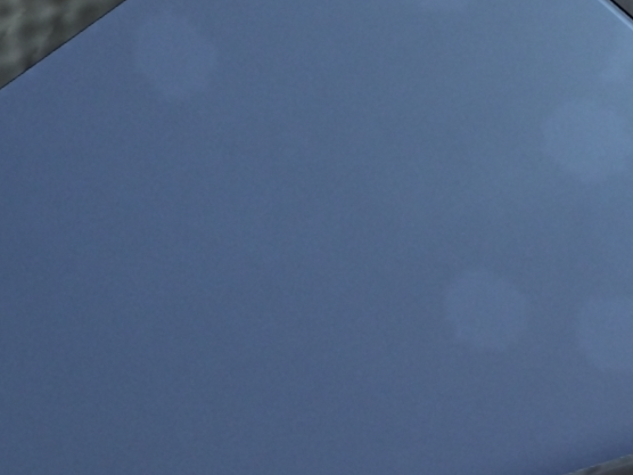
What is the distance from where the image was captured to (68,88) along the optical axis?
0.831ft

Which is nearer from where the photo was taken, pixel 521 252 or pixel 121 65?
pixel 521 252

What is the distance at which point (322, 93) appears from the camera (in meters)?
0.242

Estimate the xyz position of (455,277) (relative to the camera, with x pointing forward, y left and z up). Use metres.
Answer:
(0.220, -0.025, -0.007)

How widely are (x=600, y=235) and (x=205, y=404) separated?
7.6cm

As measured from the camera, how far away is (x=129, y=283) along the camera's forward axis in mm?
231

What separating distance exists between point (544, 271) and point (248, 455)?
60mm

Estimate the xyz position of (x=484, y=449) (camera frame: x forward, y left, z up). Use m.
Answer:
(0.206, -0.028, -0.035)

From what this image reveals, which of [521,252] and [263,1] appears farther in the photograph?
[263,1]

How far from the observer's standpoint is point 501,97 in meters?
0.235

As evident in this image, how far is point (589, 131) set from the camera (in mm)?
228

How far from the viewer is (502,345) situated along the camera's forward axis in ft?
0.699

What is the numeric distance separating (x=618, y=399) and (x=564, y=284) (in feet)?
0.074

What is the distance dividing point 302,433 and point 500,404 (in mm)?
34

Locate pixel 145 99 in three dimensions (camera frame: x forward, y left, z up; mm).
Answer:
(249, 34, 27)

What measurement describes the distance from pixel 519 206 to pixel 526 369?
0.031 m

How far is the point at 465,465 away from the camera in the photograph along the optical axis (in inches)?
8.08

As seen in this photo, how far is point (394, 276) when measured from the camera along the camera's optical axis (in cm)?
22.2

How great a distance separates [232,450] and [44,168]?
7.1 centimetres

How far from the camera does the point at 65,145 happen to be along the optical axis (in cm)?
24.7
